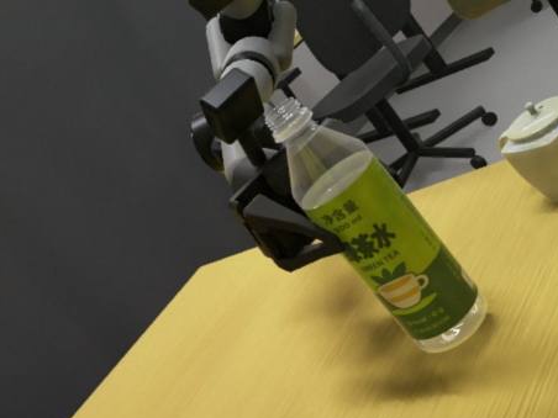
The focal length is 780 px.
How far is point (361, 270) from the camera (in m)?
0.557
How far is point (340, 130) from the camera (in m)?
0.599
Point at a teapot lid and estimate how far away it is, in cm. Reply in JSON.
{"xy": [528, 126], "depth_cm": 64.0}
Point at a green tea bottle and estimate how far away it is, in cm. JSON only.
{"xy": [328, 190], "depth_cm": 52.4}
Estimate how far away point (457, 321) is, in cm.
56.0
